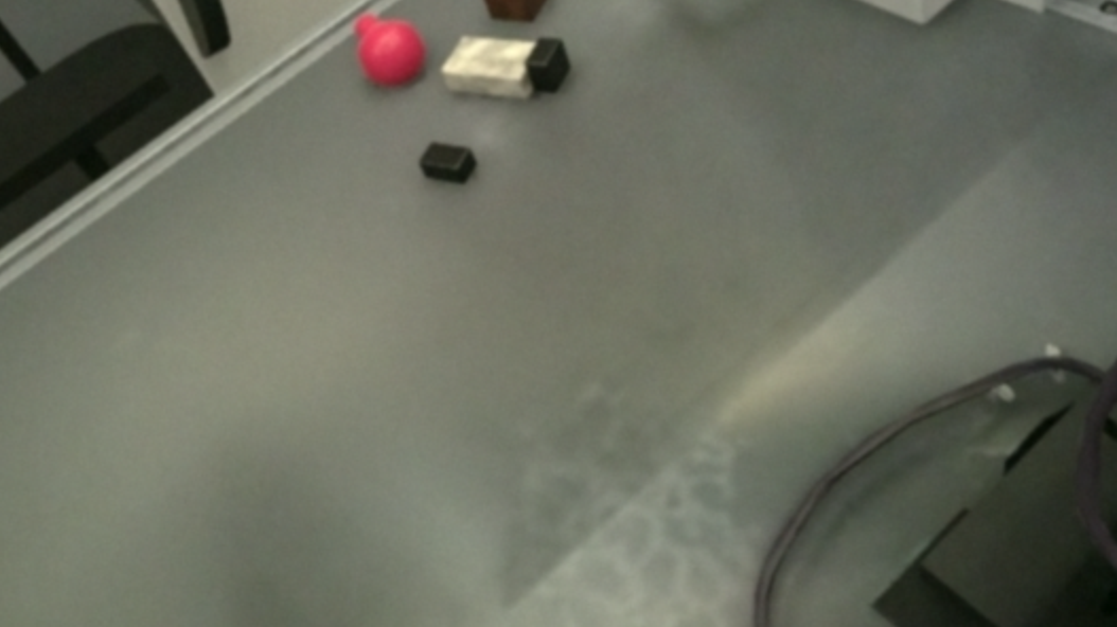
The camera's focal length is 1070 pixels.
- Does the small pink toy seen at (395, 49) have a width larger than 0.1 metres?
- no
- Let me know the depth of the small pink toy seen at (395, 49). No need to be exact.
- about 0.82 metres
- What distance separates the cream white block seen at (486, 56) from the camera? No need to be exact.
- about 0.80 metres
